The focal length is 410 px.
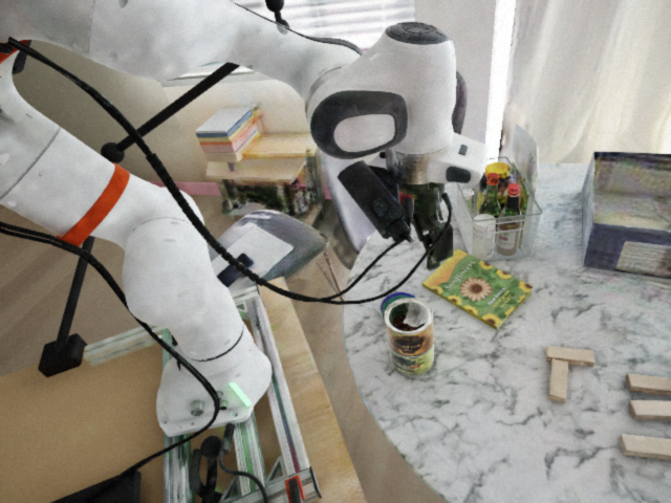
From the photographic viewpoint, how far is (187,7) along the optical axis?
37.5 cm

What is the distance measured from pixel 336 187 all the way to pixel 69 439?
3.113ft

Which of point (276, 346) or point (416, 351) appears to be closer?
point (416, 351)

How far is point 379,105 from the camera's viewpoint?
0.44 meters

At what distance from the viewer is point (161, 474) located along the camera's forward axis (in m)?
0.74

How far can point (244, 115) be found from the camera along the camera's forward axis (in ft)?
7.58

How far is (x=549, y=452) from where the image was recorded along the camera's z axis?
64.1cm

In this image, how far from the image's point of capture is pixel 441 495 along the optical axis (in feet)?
2.04

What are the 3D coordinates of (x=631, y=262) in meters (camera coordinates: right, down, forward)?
(0.611, 0.023, 0.854)

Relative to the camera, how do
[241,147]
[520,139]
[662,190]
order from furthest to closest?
[241,147]
[662,190]
[520,139]

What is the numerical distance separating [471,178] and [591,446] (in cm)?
46.8

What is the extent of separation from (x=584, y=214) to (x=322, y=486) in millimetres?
851

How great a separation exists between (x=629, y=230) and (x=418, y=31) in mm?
647

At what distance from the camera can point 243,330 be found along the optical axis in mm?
723

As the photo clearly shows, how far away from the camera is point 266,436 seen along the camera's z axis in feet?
2.51

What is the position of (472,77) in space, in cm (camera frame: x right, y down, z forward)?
(63.5, -81.0, 192.1)

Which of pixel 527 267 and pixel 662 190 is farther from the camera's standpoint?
pixel 662 190
